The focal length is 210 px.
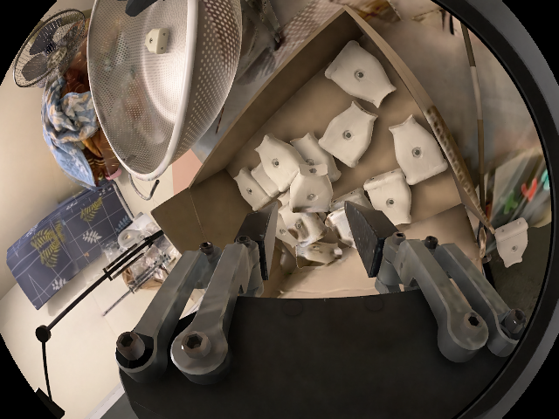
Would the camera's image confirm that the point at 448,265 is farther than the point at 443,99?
No

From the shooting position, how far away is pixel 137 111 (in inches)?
9.95

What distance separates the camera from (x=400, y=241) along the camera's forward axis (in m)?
0.065

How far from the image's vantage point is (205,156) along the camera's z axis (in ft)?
0.887

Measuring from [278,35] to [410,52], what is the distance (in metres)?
0.107

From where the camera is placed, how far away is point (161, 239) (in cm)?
157.3

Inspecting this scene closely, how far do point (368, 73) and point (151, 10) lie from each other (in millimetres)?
306

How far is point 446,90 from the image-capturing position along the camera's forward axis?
0.332 ft

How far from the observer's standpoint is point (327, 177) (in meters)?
0.155

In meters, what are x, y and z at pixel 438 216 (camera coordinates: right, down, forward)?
(0.137, 0.006, 0.146)

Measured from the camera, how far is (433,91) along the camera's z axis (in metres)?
0.108

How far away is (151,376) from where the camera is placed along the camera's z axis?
2.5 cm

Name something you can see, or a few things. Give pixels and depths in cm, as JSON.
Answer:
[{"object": "black stand", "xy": [153, 236], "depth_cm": 39.4}, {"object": "blue patterned cloth", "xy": [67, 110], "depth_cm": 64.4}]

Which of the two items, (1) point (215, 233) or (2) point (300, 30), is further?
(1) point (215, 233)

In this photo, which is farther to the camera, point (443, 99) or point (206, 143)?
point (206, 143)

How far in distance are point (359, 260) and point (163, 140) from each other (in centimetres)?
28.3

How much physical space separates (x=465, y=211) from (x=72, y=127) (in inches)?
62.00

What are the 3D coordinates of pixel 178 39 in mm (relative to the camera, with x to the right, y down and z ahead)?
(-121, -203, 173)
